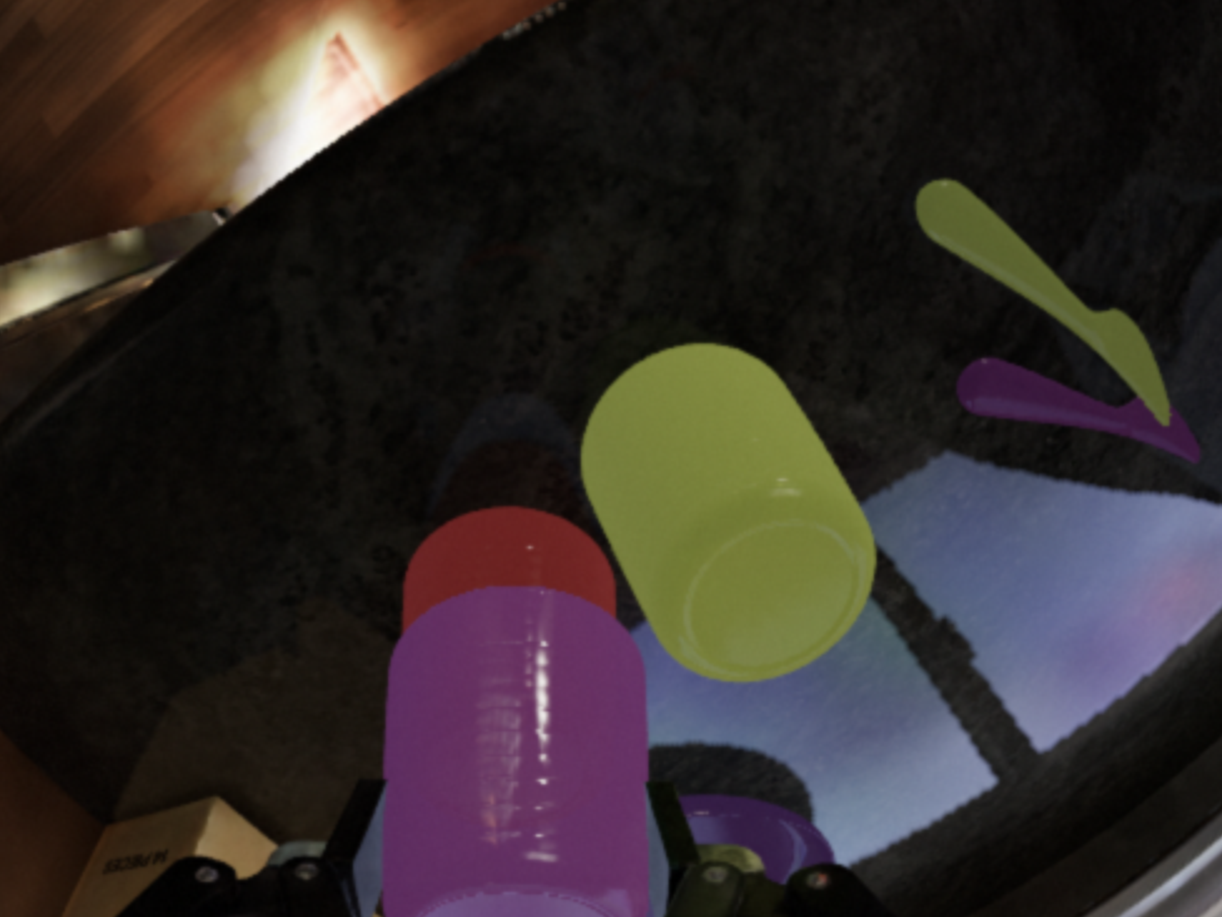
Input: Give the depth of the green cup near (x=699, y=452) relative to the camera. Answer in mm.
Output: approximately 168 millimeters
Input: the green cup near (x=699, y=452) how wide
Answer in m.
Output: approximately 0.059 meters
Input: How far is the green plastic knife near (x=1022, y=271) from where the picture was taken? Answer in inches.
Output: approximately 8.1 inches
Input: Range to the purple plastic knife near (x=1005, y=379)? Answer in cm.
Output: approximately 22.0 centimeters
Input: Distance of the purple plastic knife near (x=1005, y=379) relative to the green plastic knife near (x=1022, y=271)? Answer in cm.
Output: approximately 4.0 centimeters
